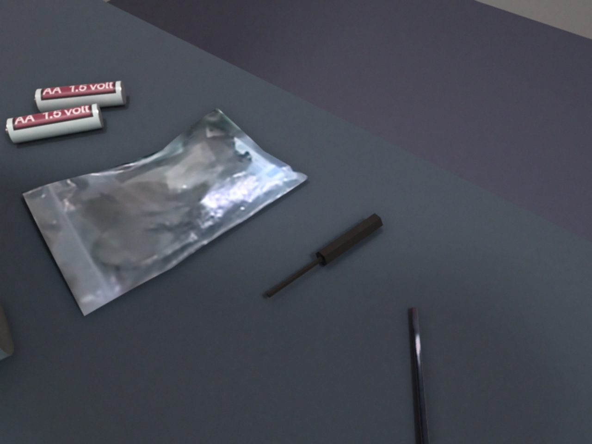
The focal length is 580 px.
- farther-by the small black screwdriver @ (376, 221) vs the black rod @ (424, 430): 6 centimetres.
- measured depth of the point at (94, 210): 27 centimetres.
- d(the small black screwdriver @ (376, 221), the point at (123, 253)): 12 centimetres.
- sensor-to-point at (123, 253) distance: 26 centimetres.
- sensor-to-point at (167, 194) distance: 28 centimetres.
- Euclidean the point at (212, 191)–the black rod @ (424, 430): 14 centimetres.
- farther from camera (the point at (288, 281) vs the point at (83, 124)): The point at (83, 124).
